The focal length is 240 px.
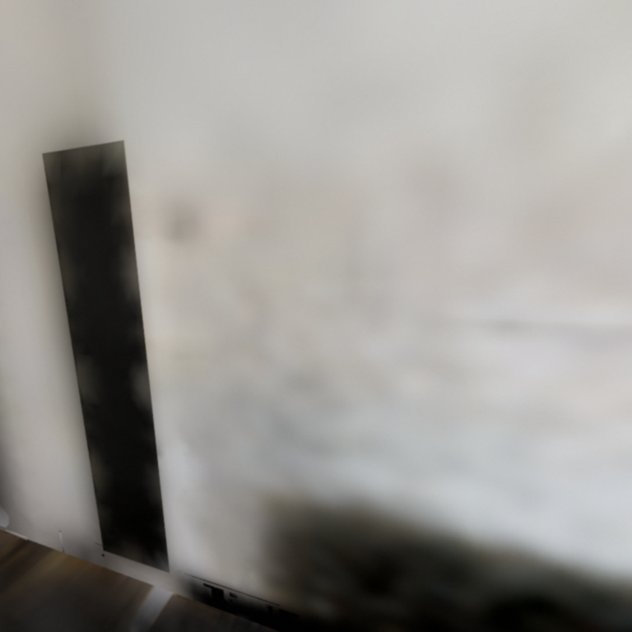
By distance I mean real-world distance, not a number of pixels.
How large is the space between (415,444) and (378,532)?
32.5cm

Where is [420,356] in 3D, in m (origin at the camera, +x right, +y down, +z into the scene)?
(0.274, 0.107, 0.621)

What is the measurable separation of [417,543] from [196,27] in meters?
1.574

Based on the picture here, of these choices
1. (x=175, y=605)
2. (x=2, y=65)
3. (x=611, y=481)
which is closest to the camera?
(x=611, y=481)

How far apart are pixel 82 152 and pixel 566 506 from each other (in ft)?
5.674

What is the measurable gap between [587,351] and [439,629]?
930 millimetres

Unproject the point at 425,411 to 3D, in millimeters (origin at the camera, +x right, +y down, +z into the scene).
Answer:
(297, 257, 638)

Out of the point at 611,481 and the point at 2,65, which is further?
the point at 2,65

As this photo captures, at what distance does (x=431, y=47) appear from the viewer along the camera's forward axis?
52.0cm

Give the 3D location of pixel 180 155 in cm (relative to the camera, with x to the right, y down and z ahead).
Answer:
(-39.8, -47.3, 69.4)

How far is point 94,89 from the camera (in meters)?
0.729

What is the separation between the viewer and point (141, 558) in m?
1.003

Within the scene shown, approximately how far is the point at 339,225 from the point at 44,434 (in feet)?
4.972

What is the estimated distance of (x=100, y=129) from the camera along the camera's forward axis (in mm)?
744

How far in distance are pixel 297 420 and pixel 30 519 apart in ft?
5.111

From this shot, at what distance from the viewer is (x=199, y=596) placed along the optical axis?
3.130ft

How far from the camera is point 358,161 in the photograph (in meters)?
0.587

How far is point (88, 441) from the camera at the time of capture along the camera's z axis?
38.30 inches

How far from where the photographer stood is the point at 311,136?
604 millimetres

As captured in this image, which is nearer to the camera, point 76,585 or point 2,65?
point 2,65

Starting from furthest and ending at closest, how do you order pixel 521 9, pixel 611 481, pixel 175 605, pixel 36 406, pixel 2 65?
pixel 36 406, pixel 175 605, pixel 2 65, pixel 611 481, pixel 521 9

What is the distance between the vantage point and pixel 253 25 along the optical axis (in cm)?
59.8

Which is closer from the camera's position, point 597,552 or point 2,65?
point 597,552
